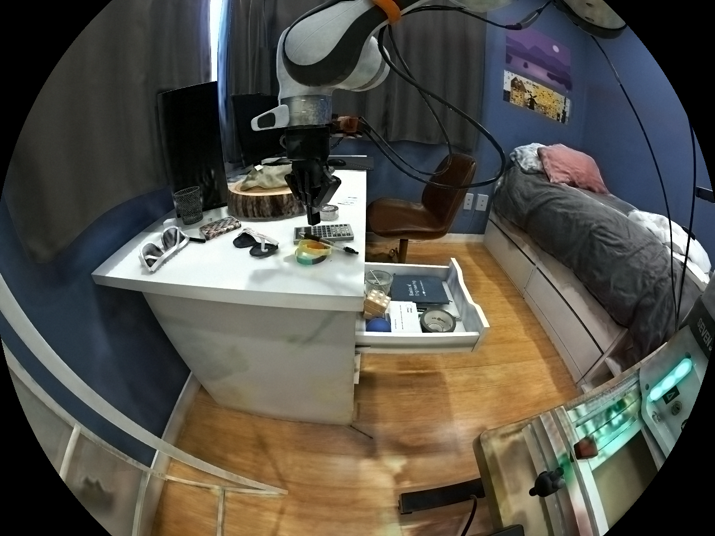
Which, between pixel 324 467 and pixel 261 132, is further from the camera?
pixel 261 132

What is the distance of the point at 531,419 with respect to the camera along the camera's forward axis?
21.4 centimetres

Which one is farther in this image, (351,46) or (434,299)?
(434,299)

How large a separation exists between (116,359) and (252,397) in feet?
1.651

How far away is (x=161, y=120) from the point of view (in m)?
0.507

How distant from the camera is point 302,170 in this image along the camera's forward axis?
400mm

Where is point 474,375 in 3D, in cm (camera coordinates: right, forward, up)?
(56.9, 105.0, -52.3)

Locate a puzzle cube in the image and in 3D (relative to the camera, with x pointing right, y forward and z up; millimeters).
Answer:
[376, 303], at (48, 618, -88)

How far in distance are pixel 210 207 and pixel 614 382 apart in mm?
1120

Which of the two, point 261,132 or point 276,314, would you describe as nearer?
point 276,314

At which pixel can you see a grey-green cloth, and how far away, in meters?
(257, 180), 0.665 meters

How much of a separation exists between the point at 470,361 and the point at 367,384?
53.9 cm

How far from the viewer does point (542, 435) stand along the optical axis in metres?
0.162

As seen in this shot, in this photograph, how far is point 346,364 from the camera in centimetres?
60.5

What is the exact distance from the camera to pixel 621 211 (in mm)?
990

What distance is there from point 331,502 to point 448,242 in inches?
82.27

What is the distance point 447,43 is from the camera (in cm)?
117.1

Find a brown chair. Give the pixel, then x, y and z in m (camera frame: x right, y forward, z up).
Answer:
(408,224), at (0.273, 1.323, 0.237)

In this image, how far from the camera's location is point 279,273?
1.452 feet

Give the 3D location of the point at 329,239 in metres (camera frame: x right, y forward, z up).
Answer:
(-0.061, 0.538, 0.061)
